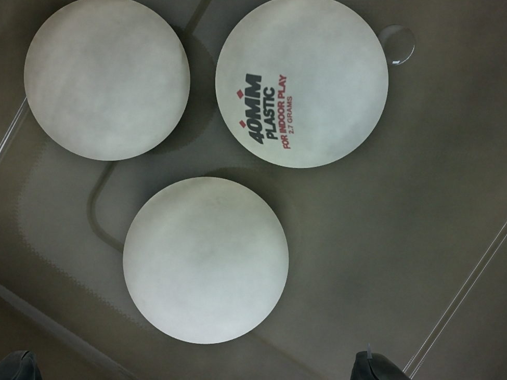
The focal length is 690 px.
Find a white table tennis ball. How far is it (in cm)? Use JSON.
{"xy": [214, 226], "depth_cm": 15.2}
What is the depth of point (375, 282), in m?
0.18
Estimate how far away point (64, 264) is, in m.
0.20
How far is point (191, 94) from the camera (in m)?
0.19
